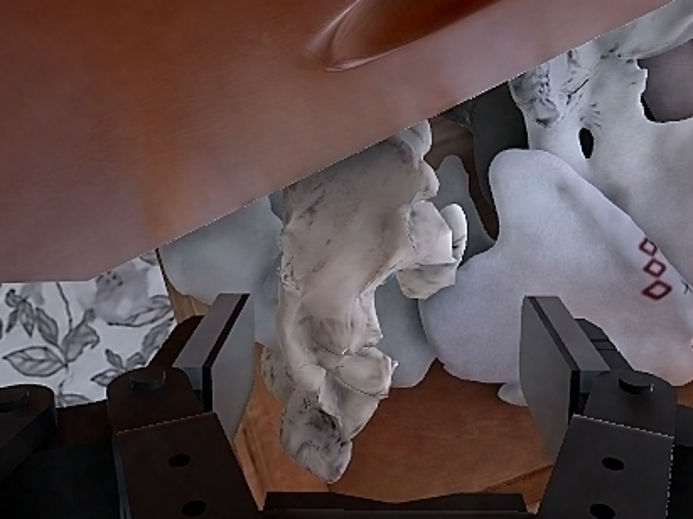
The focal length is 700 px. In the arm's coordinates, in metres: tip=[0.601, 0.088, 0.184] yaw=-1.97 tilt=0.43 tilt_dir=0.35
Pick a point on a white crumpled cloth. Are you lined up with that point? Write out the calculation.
White crumpled cloth: at (400, 233)
Spot straight below the gripper: (481, 304)
Gap right in the picture ≈ -0.018 m
Gap up in the picture ≈ 0.026 m
Picture right, in the arm's axes = (cos(yaw), sin(yaw)) = (cos(-1.97), sin(-1.97)) = (-0.389, -0.921)
Picture up, in the arm's axes = (-sin(yaw), cos(yaw)) = (0.921, -0.389)
Move = gap right × picture right + gap up × picture up = -0.018 × (-0.389, -0.921) + 0.026 × (0.921, -0.389) = (0.031, 0.006) m
Goal = tip + move = (0.601, 0.088) + (0.031, 0.006) = (0.632, 0.094) m
Length of the move = √(0.031² + 0.006²) = 0.032 m
Lined up (within 0.02 m)? 0.032 ≥ 0.02, so no
